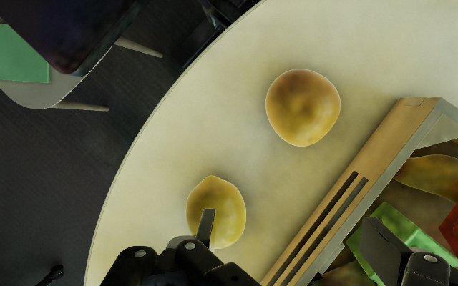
Checking alignment with the yellow orange fruit located at (305, 94): does the arm go left or right?
right
Quick one: lateral offset from the jaws to the point at (360, 147)? In millimetres, please. Don't use digits.
eighty-three millimetres right
In image terms, is the point at (28, 13) left of the end effector?
yep
From the tips of the fingers, how far forward along the approach axis is the yellow orange fruit located at (305, 94)? In millimetres, please. Don't use digits.
fifty-three millimetres
How far ahead of the fingertips is the point at (360, 147), measured along the gripper's pointing direction? In millimetres, please. Don't use digits.
one hundred five millimetres
Which vertical adjustment, up or down in the camera picture, aims the jaws straight at the yellow orange fruit located at (305, 94)?
up
